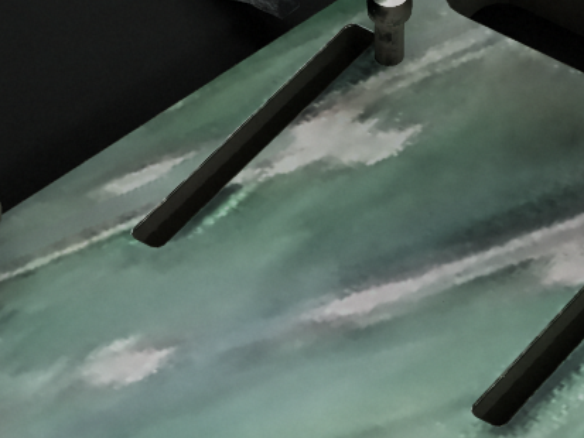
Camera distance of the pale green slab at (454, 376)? 1077 mm, roughly.
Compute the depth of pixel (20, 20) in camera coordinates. Roughly 1208 mm from the viewpoint.
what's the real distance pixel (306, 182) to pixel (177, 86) That's roughly 76 mm.
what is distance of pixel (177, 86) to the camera The depth is 1187 mm.
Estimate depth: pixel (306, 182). 1127 mm, roughly.
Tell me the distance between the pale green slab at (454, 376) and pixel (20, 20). Approximately 202 mm.
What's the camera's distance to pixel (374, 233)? Roughly 1113 mm.
